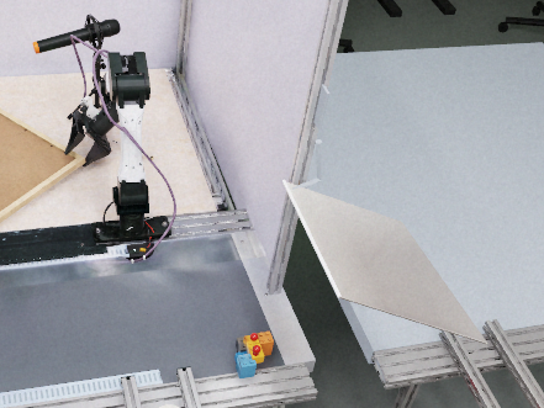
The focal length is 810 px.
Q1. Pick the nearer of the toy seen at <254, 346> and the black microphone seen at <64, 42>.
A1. toy

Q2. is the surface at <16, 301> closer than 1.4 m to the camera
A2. No.

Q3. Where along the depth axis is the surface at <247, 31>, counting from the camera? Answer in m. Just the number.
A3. 2.07

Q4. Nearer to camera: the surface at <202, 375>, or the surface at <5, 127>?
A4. surface at <202, 375>

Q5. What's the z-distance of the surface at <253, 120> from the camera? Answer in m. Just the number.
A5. 2.09

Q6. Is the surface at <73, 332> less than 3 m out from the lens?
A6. Yes.

